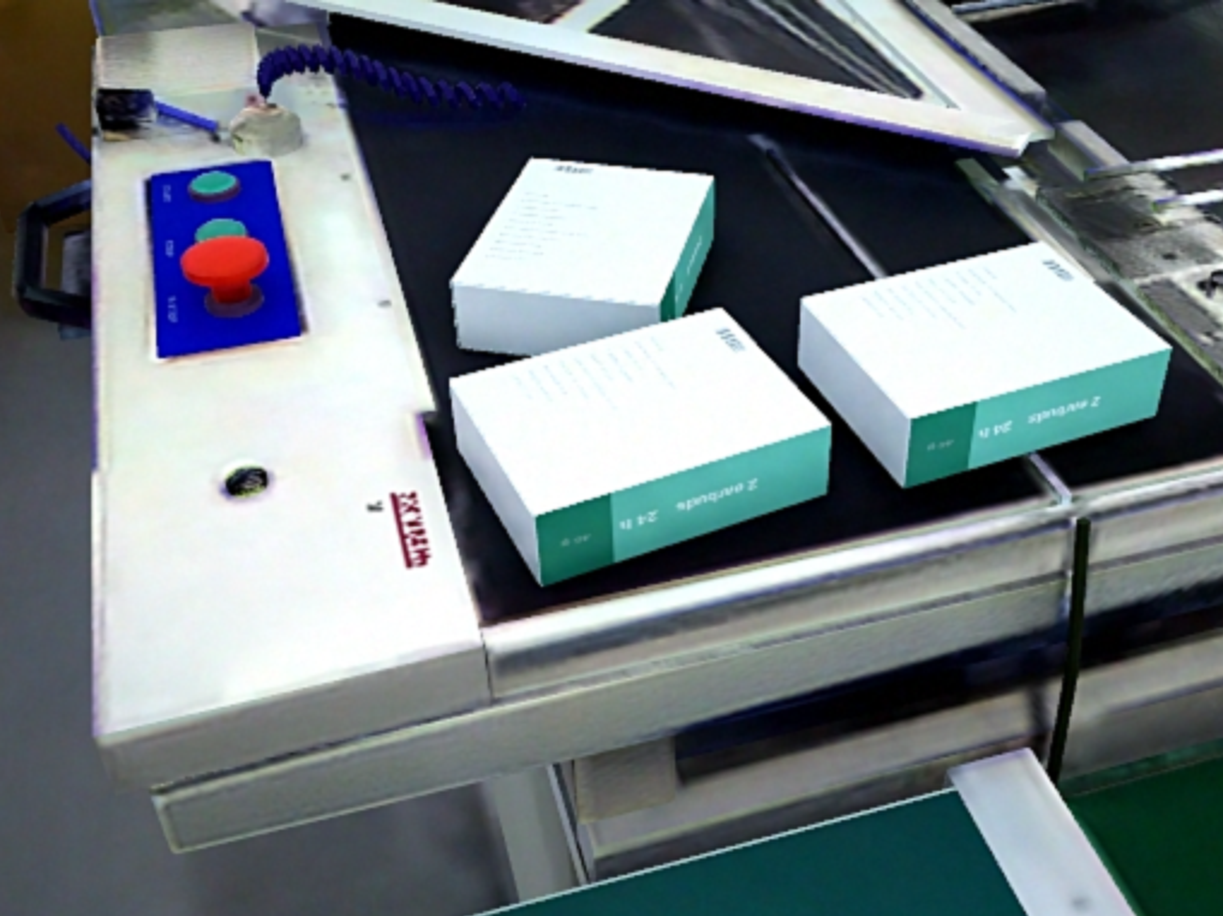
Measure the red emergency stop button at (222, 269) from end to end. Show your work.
Actual size ≈ 3.6 cm
Edge pixels: (183, 269), (264, 269)
Size in the image = 264 - 183 = 81 px
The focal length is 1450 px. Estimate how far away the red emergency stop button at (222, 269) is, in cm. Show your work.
Depth = focal length × actual size / size in the image = 1450 × 3.6 / 81 = 64.4 cm
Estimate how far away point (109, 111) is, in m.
0.815
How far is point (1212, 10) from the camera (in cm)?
103.9
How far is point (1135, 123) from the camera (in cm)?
91.3
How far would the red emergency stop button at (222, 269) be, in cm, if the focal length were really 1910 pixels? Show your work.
Depth = focal length × actual size / size in the image = 1910 × 3.6 / 81 = 84.9 cm
